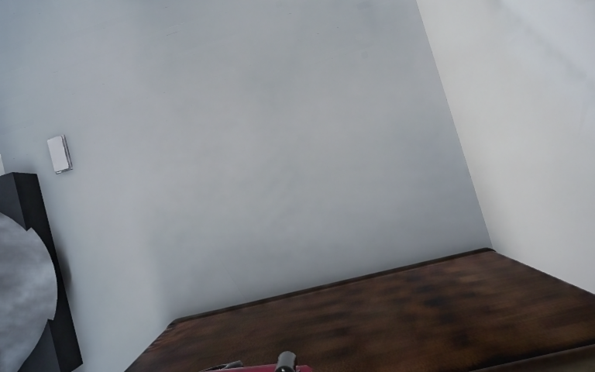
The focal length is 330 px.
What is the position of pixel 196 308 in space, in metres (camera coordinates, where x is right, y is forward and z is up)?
(-0.085, 0.278, -0.103)

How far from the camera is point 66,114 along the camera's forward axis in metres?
0.29

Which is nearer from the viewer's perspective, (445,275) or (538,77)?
(445,275)

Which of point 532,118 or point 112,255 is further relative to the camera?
point 112,255

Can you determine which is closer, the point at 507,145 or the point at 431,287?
the point at 431,287

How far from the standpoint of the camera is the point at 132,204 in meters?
0.28

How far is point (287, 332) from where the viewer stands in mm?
200

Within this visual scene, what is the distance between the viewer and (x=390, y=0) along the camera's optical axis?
272 millimetres

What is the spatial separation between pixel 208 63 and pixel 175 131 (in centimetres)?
6.4

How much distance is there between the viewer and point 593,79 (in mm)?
261

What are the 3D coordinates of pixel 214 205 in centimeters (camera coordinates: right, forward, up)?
(-7.0, 27.9, -1.7)

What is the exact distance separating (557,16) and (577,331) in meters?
0.25

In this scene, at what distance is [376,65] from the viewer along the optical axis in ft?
0.89

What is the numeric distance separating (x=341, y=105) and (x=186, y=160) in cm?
13.9

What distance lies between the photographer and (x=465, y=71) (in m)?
0.27

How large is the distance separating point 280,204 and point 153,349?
0.14 m

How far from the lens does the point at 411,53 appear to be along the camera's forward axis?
269 mm

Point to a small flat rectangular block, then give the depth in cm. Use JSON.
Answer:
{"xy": [60, 148], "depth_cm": 28.8}
